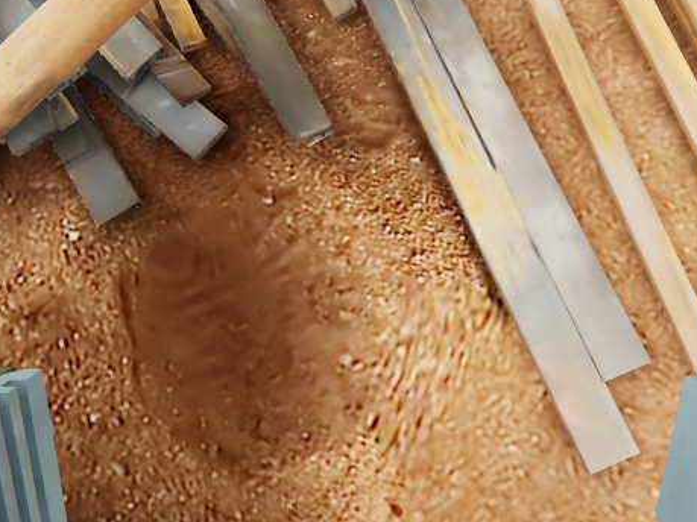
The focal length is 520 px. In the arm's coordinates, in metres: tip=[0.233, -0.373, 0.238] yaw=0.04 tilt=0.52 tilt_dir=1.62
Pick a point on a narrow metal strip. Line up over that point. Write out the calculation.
Narrow metal strip: pixel (630, 207)
Going straight down, the gripper lands at: (333, 448)
Gap right in the picture ≈ 0.188 m
Gap up in the picture ≈ 0.150 m
Picture right, in the arm's axes = (cos(yaw), sin(yaw)) = (cos(0.04), sin(0.04)) = (0.999, 0.040)
Picture up, in the arm's axes = (-sin(yaw), cos(yaw)) = (-0.040, 0.999)
Move = gap right · picture right + gap up · picture up = 0.188 · (0.999, 0.040) + 0.150 · (-0.040, 0.999) = (0.182, 0.157) m
Target = tip + move = (0.233, -0.373) + (0.182, 0.157) = (0.415, -0.216) m
Distance to move = √(0.182² + 0.157²) = 0.240 m
Lined up already (within 0.02 m)? 0.240 ≥ 0.02, so no
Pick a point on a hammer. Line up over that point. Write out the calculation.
Hammer: pixel (28, 75)
Going straight down, the gripper lands at: (333, 448)
Gap right in the picture ≈ -0.161 m
Gap up in the picture ≈ 0.190 m
Picture right, in the arm's axes = (cos(yaw), sin(yaw)) = (cos(0.04), sin(0.04)) = (0.999, 0.040)
Picture up, in the arm's axes = (-sin(yaw), cos(yaw)) = (-0.040, 0.999)
Move = gap right · picture right + gap up · picture up = -0.161 · (0.999, 0.040) + 0.190 · (-0.040, 0.999) = (-0.168, 0.183) m
Target = tip + move = (0.233, -0.373) + (-0.168, 0.183) = (0.065, -0.190) m
Distance to move = √((-0.168)² + 0.183²) = 0.248 m
Lined up already (within 0.02 m)? 0.248 ≥ 0.02, so no
